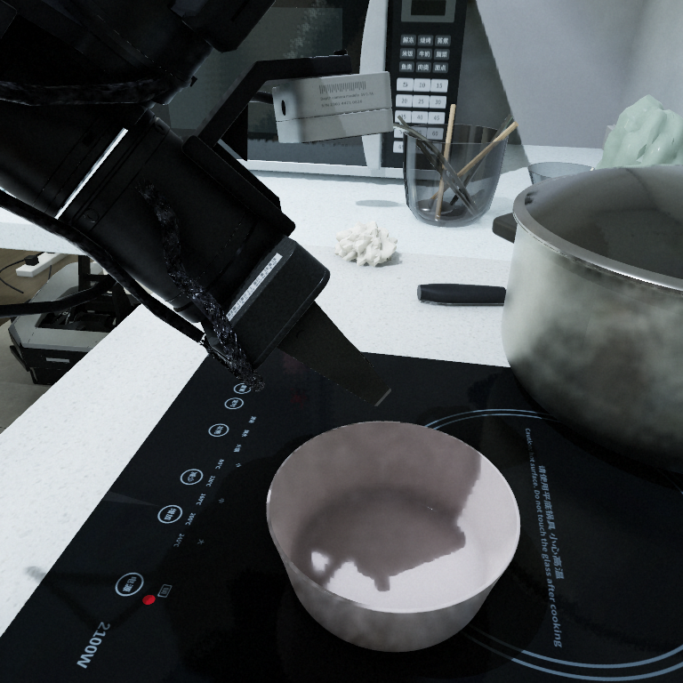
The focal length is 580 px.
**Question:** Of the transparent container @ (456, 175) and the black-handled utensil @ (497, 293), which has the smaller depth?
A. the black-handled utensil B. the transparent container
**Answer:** A. the black-handled utensil

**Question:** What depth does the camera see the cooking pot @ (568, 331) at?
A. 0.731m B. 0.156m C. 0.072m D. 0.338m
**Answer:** D. 0.338m

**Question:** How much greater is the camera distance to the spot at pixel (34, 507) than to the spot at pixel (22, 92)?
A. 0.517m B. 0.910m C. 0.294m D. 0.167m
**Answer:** D. 0.167m

